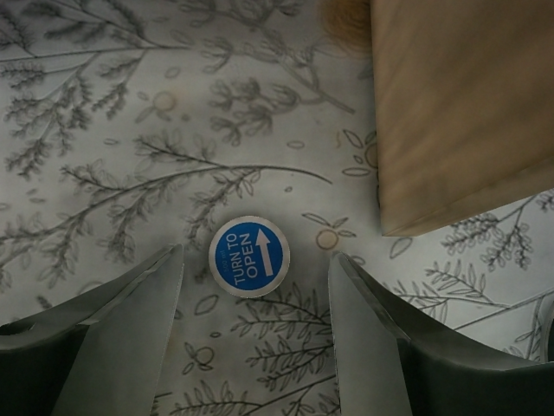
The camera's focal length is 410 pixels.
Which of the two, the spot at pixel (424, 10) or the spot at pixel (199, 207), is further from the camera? the spot at pixel (199, 207)
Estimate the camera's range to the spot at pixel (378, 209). roughly 0.168 meters
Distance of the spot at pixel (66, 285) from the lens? roughly 0.161 meters
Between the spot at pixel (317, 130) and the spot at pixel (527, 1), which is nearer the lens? the spot at pixel (527, 1)
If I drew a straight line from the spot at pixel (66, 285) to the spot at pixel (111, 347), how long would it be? roughly 0.087 meters
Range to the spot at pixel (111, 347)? roughly 0.088 meters
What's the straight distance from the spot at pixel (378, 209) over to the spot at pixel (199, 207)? roughly 0.073 meters
